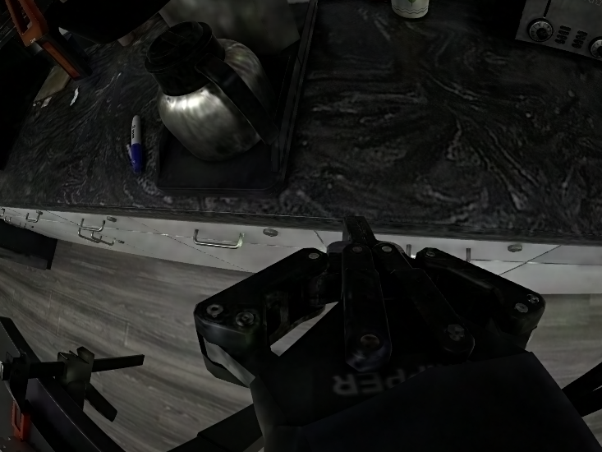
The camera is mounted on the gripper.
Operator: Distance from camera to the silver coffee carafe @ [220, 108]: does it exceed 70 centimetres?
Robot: no
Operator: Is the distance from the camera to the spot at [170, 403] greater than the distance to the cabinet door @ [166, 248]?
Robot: yes
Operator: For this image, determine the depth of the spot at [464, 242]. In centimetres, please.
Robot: 42 centimetres
